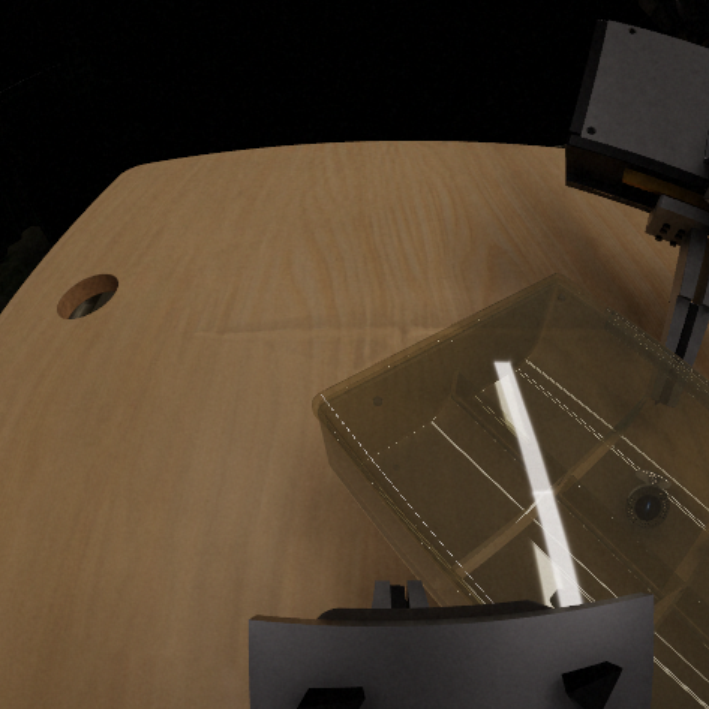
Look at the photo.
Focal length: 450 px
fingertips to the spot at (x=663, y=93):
23.0 cm
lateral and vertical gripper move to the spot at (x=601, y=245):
right by 15.7 cm, up by 14.6 cm
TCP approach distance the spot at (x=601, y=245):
18.3 cm
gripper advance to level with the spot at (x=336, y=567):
3.2 cm
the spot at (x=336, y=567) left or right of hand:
left
